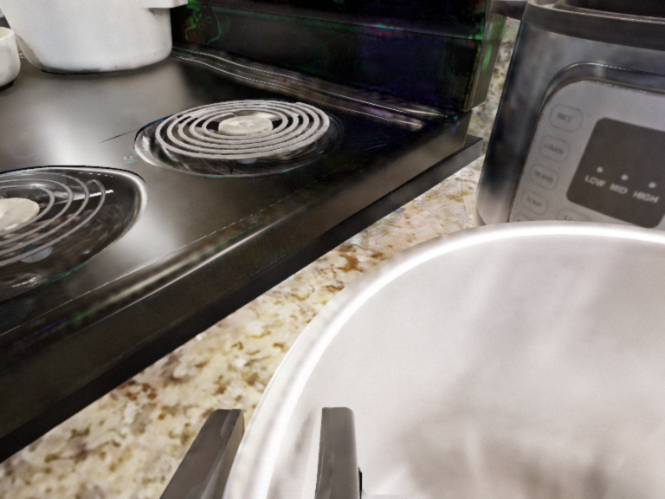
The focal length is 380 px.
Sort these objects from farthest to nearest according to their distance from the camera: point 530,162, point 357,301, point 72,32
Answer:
point 72,32 > point 530,162 > point 357,301

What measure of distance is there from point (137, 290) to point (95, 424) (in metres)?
0.08

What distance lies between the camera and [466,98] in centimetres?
44.3

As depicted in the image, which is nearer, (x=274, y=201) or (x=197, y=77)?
(x=274, y=201)

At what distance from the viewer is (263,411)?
3.03 inches

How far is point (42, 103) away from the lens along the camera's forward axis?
1.617 ft

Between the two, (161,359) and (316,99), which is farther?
(316,99)

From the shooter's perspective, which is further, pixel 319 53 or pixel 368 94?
pixel 319 53

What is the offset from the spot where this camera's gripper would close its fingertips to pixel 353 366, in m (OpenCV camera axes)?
(0.018, -0.012, 0.022)

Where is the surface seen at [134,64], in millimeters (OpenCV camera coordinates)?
(-314, -293, 610)

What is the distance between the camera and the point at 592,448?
0.19 metres

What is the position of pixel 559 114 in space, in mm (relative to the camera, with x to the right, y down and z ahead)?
(123, -73, 208)

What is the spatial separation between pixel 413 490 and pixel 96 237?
0.30m

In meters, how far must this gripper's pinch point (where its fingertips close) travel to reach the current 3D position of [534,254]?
0.10

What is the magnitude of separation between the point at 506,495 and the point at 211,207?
262mm

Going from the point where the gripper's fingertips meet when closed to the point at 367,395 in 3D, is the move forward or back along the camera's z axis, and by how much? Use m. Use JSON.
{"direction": "forward", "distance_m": 0.044}

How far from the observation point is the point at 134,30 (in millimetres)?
584

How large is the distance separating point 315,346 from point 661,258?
12.2 centimetres

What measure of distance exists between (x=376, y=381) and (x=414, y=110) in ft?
1.30

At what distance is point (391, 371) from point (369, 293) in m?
0.05

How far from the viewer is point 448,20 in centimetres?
42.1

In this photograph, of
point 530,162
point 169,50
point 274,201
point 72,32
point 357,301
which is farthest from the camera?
point 169,50

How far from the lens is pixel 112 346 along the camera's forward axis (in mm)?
219

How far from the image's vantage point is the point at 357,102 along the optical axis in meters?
0.50

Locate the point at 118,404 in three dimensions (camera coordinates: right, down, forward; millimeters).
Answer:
(-126, 91, 225)

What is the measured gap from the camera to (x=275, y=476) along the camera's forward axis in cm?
6.9

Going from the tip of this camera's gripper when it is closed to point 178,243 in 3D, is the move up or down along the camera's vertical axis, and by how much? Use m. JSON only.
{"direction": "up", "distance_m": 0.051}
